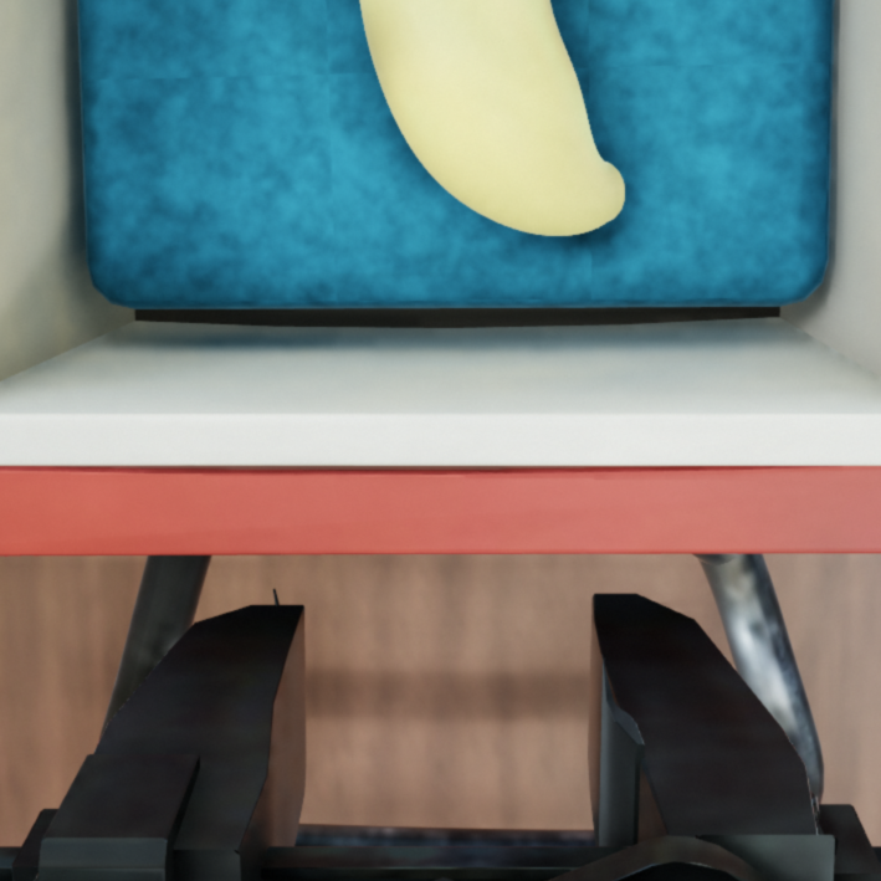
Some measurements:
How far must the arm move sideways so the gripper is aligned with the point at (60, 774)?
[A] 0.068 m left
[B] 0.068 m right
A
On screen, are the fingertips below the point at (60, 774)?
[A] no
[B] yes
A
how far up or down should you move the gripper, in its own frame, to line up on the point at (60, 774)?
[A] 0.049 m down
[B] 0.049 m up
A
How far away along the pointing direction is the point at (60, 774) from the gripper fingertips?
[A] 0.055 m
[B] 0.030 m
A
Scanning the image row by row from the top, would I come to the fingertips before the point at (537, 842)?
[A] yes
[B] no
A
